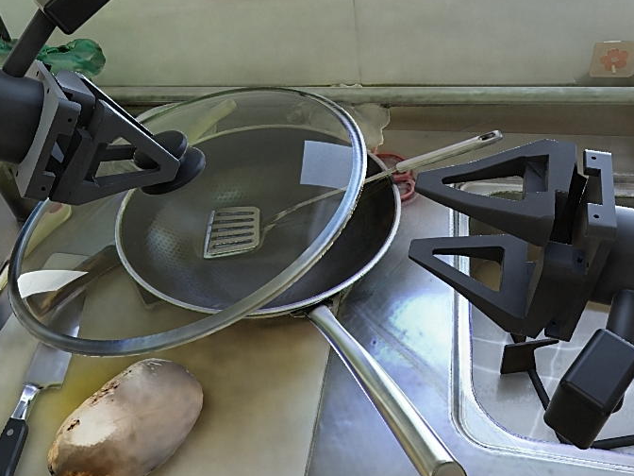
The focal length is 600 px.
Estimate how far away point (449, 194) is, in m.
0.34
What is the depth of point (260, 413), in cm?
60.0
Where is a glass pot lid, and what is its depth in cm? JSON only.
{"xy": [104, 287], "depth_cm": 38.7}
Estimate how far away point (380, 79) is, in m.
0.90
